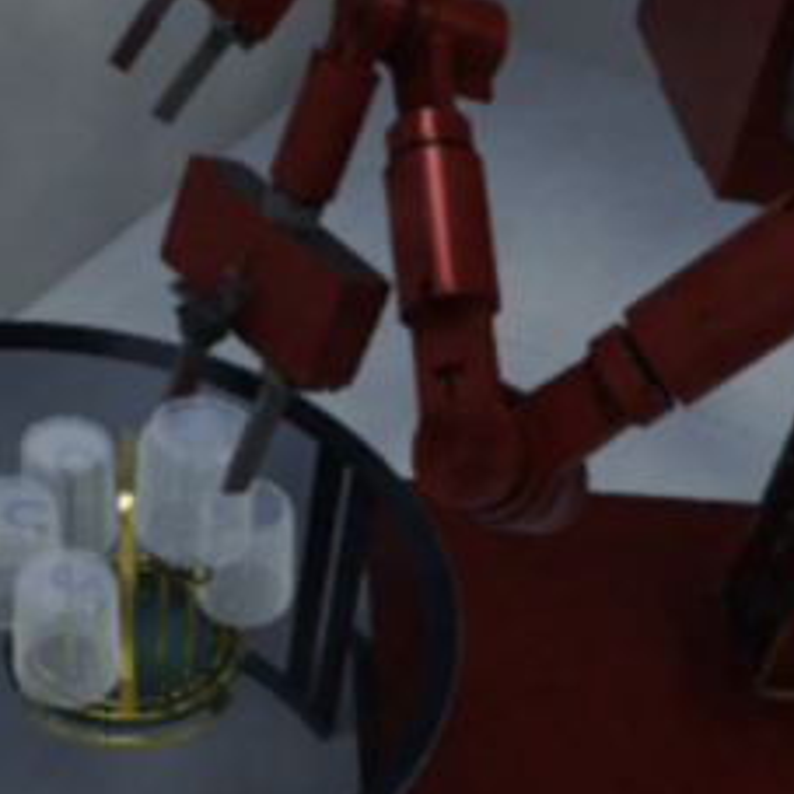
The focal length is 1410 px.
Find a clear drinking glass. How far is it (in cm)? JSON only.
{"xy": [57, 624], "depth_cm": 99.1}
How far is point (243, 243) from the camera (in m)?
0.88
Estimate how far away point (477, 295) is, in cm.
78.5
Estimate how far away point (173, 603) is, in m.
1.24
